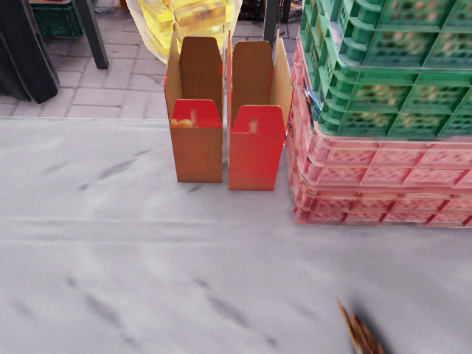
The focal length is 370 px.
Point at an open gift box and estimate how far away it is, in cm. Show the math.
Pixel: (197, 164)
Opposite edges: (192, 182), (194, 36)
Size in pixels = √((194 − 192)² + (182 − 36)²) = 146 px
Actual size ≈ 42.9 cm
Depth = focal length × actual size ÷ size in pixels = 370 × 42.9 ÷ 146 = 108.7 cm
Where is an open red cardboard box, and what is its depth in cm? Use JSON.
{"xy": [264, 140], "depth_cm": 96.0}
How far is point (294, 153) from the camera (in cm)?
111.4
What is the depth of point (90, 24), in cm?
142.4
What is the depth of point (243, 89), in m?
1.17
